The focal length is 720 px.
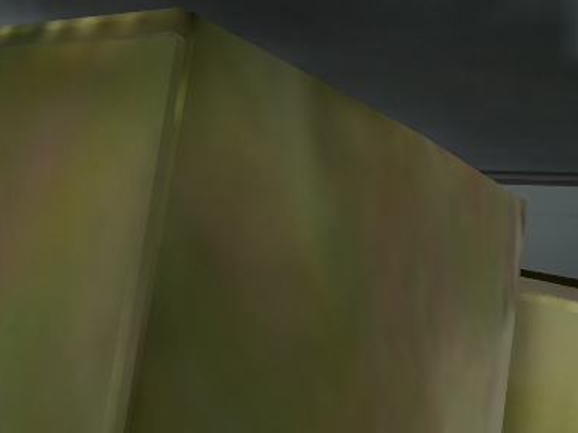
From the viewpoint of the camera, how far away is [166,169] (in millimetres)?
63

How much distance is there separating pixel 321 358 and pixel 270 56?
0.036 meters

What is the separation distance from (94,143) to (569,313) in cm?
13.8

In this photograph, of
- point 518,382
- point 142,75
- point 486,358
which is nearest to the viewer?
point 142,75

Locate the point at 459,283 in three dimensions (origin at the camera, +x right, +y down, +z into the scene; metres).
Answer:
(0.030, 0.012, 0.124)

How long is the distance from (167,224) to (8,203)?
18 mm

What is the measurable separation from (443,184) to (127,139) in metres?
0.064

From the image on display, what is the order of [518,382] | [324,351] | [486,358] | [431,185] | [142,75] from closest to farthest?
[142,75] < [324,351] < [431,185] < [486,358] < [518,382]

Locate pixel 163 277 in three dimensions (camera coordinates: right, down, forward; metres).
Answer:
(-0.011, 0.005, 0.063)

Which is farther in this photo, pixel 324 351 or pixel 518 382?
pixel 518 382

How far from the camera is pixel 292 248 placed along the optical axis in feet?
0.260

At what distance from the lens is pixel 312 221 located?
0.082 metres

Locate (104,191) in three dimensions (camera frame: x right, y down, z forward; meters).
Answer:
(-0.016, -0.002, 0.063)

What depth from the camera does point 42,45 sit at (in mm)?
71

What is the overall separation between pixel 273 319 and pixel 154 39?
0.105ft

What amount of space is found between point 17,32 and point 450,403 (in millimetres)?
91

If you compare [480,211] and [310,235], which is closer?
[310,235]

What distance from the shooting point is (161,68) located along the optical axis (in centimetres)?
6.1

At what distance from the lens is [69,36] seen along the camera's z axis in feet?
0.237

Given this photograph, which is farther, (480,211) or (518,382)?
(518,382)

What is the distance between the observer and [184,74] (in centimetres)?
6.4

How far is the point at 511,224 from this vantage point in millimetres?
146

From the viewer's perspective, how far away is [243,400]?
2.91 inches
